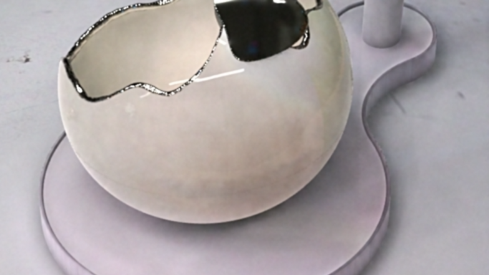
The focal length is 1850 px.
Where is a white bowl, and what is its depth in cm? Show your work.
Position in the image: (178, 105)
Edge pixels: (59, 111), (349, 111)
Size in pixels = 349 - 59 = 290 px
True size ≈ 13.0 cm
Depth = focal length × true size / size in pixels = 1850 × 13.0 / 290 = 82.9 cm
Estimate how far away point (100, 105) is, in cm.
80.6
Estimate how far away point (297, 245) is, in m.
0.85
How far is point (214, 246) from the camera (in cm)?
85.2
